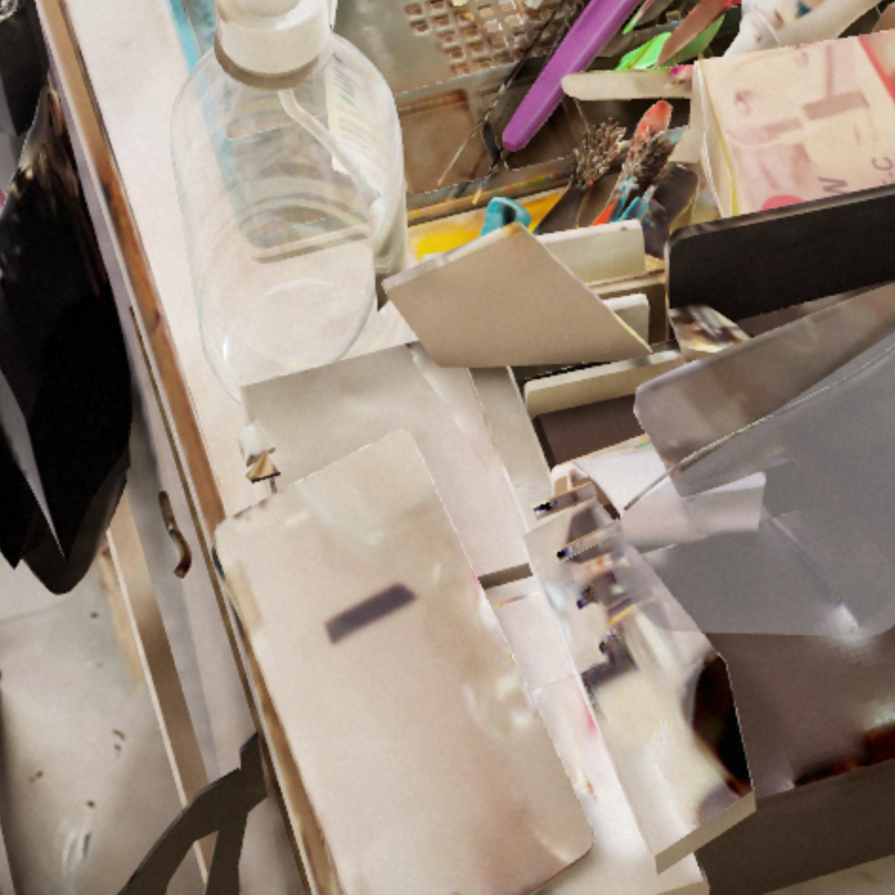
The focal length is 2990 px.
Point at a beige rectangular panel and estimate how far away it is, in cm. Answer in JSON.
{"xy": [427, 795], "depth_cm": 80.7}
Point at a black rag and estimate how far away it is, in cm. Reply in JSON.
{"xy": [59, 391], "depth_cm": 119.1}
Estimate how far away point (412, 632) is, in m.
0.830
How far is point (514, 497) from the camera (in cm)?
86.5
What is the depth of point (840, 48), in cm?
98.5
